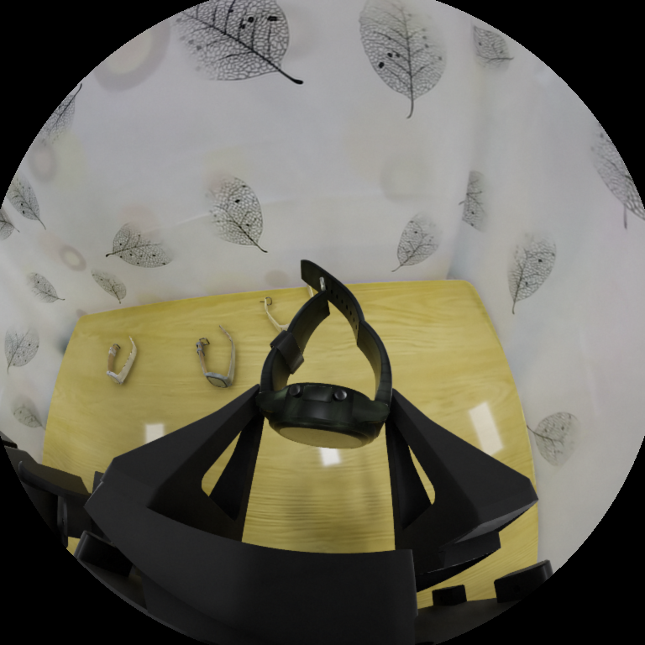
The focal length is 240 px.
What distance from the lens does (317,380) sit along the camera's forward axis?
317mm

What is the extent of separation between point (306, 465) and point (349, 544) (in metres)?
0.121

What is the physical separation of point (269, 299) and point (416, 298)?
258 millimetres

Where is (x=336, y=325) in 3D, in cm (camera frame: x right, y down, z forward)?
(2.1, 0.5, 36.5)

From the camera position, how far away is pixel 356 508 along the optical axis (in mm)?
219

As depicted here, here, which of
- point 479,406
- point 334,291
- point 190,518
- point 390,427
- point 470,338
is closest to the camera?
point 190,518

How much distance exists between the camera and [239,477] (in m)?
0.078

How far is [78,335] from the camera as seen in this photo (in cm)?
37.4

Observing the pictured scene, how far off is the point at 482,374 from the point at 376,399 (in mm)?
316

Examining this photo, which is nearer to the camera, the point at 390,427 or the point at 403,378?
the point at 390,427

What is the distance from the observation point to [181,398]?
30.2 centimetres

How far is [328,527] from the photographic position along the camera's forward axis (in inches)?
8.13

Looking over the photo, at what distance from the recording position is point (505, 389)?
0.286m

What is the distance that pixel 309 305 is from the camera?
0.134 meters

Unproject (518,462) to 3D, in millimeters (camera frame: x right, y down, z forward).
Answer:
(292, 208, 219)

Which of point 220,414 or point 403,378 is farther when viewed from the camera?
point 403,378

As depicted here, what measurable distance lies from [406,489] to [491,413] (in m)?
0.301
